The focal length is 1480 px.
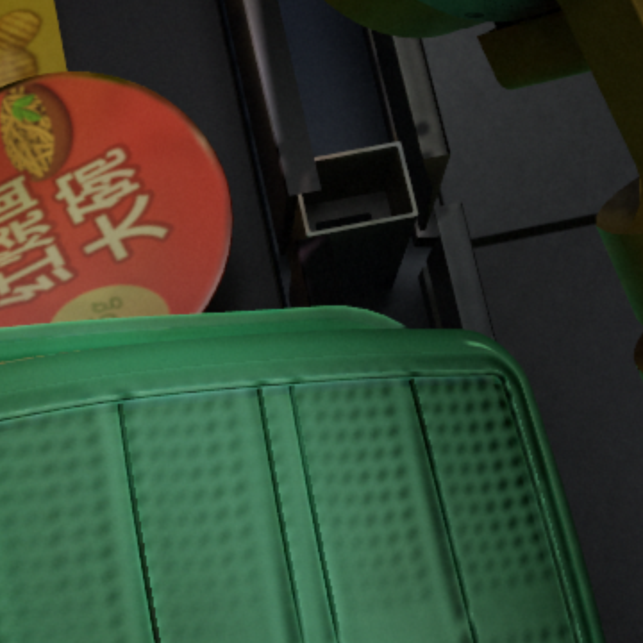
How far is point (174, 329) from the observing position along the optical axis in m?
0.589

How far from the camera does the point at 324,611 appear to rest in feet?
1.572

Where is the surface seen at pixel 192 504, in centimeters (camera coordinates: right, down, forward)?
(-4.1, 5.8, 46.7)

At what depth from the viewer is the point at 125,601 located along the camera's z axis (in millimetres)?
448

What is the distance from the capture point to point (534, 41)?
324mm

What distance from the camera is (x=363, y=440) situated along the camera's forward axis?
50.2 centimetres

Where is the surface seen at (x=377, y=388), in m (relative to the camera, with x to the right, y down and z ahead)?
(0.019, 0.023, 0.510)

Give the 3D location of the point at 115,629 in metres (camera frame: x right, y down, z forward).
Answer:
(-0.062, 0.092, 0.444)

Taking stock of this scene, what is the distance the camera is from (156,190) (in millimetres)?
641

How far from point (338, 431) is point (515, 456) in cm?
6.9

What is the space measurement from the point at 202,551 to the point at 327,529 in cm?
4.5

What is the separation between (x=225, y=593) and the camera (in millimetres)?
465

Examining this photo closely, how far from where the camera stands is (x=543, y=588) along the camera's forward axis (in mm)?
516

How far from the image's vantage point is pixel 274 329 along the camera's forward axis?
1.999 feet
